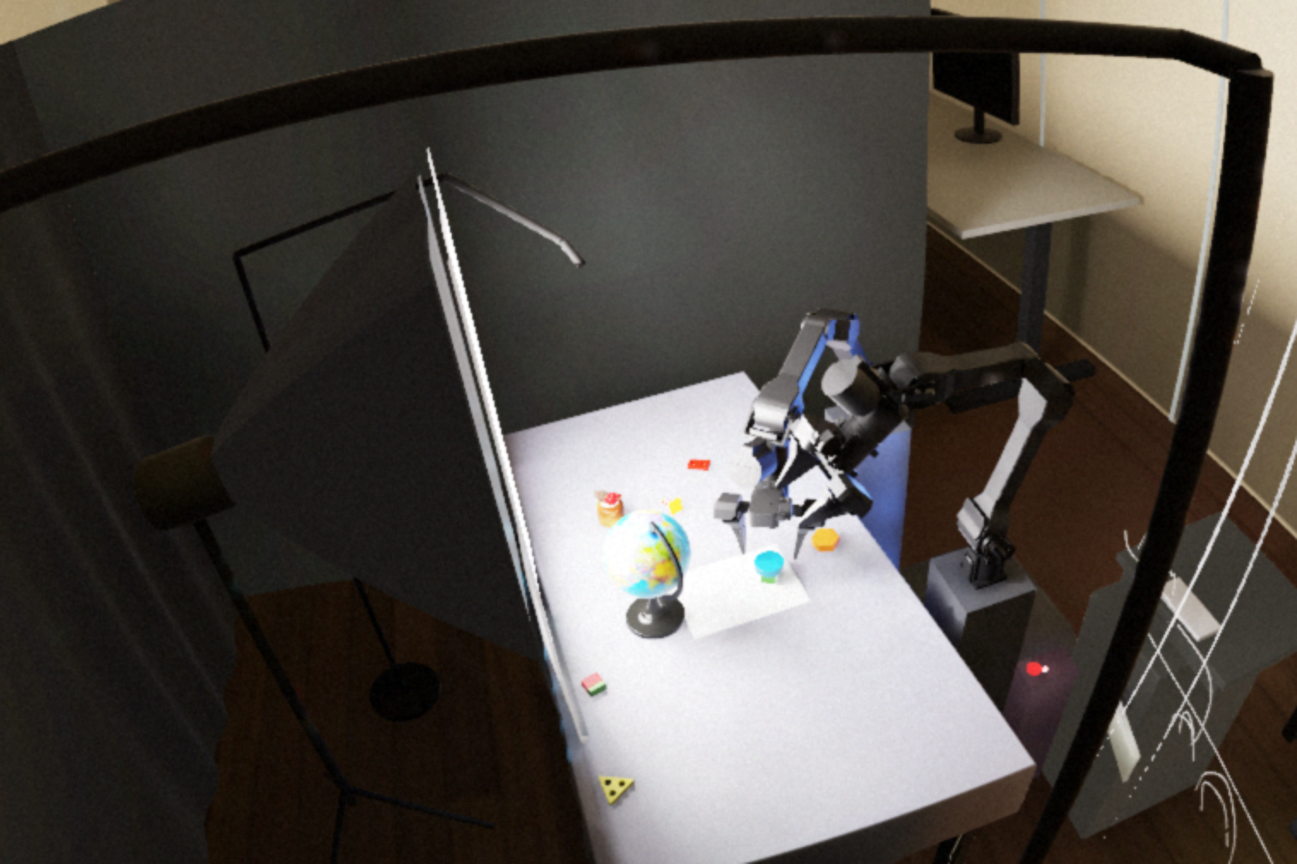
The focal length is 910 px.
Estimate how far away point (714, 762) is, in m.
1.203
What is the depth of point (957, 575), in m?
1.397
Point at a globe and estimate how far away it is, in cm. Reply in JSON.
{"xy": [640, 555], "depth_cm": 132.7}
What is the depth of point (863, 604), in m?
1.393
